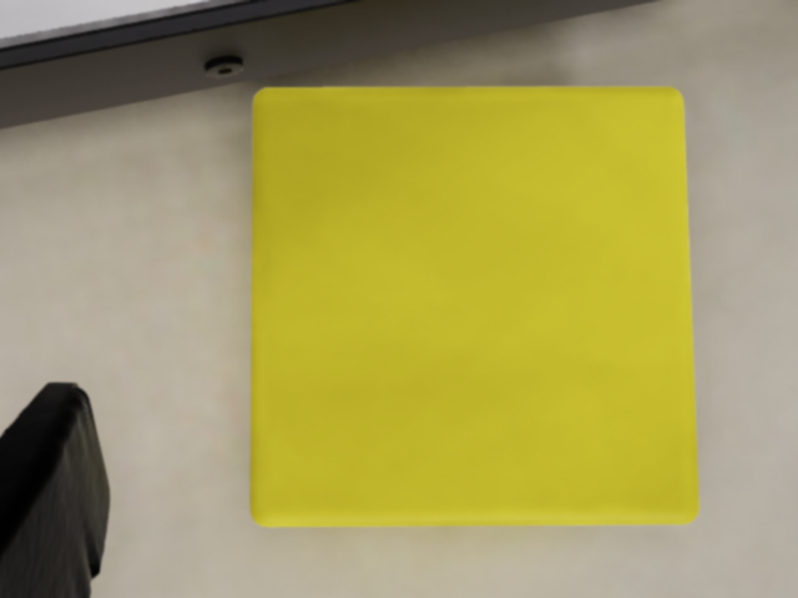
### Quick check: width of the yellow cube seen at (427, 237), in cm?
6.0

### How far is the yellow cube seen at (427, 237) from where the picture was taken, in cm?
14.1

